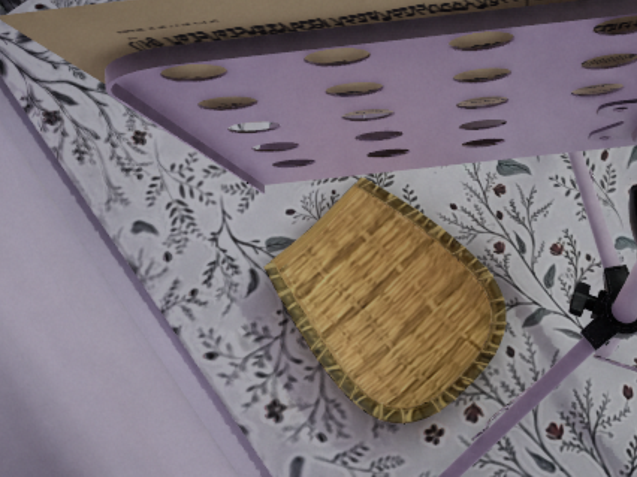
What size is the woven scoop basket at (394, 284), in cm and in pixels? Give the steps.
Physical size ≈ 20.4 cm
Edges: (315, 223), (467, 387)
Size in the image = sqrt((467 - 315)^2 + (387 - 223)^2) = 224 px
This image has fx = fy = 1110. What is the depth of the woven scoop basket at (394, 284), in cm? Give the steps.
Depth = focal length * physical size / size in the image = 1110 * 20.4 / 224 = 101.1 cm
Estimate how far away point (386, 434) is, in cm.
99.3
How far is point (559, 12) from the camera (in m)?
0.302
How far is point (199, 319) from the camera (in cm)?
103.0
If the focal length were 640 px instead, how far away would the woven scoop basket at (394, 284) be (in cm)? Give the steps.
Depth = focal length * physical size / size in the image = 640 * 20.4 / 224 = 58.3 cm
